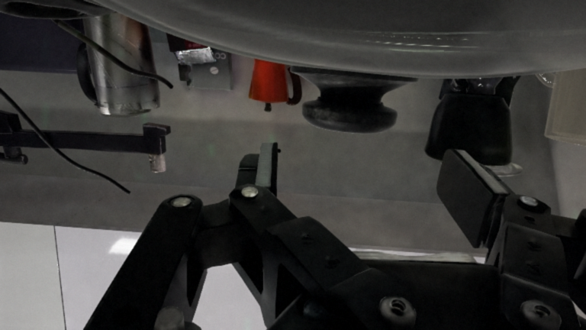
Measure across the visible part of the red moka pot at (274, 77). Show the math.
Physical span ~ 12.9 cm
Edges: (250, 83), (302, 91)
Span in pixels = sqrt((302 - 250)**2 + (91 - 83)**2) = 53 px
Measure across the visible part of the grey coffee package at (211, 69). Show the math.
Physical span ~ 10.3 cm
Edges: (192, 69), (231, 69)
Span in pixels = 231 - 192 = 39 px
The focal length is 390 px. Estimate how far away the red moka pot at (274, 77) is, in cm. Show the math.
Depth = focal length * physical span / span in pixels = 390 * 12.9 / 53 = 94.9 cm
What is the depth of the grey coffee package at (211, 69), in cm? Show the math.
Depth = focal length * physical span / span in pixels = 390 * 10.3 / 39 = 103.0 cm
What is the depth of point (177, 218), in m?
0.099
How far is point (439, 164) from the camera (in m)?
1.096
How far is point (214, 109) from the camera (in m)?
1.093
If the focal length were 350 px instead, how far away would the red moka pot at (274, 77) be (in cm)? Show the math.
Depth = focal length * physical span / span in pixels = 350 * 12.9 / 53 = 85.2 cm
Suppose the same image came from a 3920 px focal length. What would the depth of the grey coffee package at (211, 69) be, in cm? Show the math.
Depth = focal length * physical span / span in pixels = 3920 * 10.3 / 39 = 1035.3 cm
